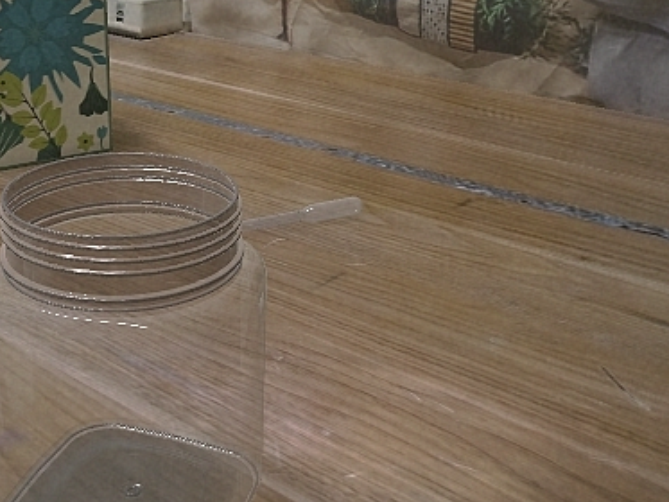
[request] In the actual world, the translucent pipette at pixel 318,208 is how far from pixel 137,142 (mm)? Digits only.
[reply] 217
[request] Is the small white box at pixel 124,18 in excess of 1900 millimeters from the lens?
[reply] No.
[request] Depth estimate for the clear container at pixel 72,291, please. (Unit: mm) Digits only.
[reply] 282
